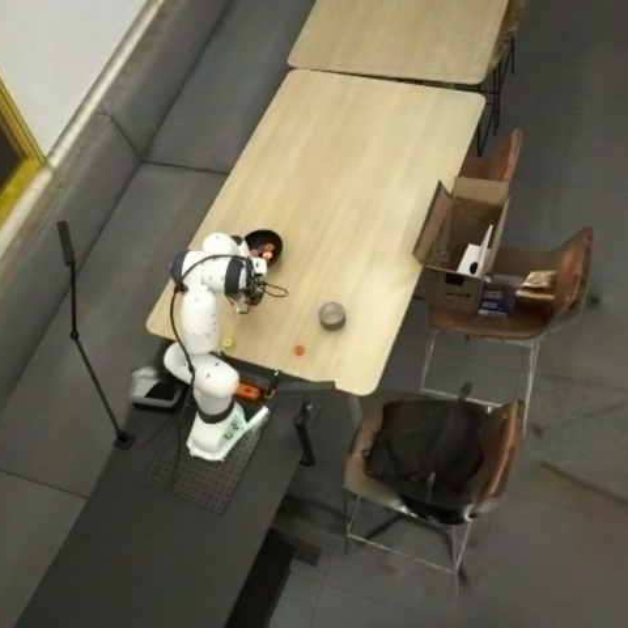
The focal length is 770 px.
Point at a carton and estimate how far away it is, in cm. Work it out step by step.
Pixel: (465, 296)
Edge pixels: (437, 306), (479, 179)
Size in the image = √((479 - 437)² + (306 - 179)²) = 134 px
Actual size ≈ 50.7 cm
Depth = focal length × actual size / size in the image = 770 × 50.7 / 134 = 291.3 cm
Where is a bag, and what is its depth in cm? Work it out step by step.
Pixel: (425, 466)
Edge pixels: (414, 499), (441, 399)
Size in the image = √((441 - 414)² + (499 - 399)²) = 104 px
Actual size ≈ 34.9 cm
Depth = focal length × actual size / size in the image = 770 × 34.9 / 104 = 258.4 cm
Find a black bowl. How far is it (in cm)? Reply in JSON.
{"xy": [253, 240], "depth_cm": 300.9}
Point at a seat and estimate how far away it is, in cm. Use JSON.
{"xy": [491, 478], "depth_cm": 243.9}
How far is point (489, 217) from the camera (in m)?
2.999
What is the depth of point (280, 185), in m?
3.188
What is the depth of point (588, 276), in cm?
271.1
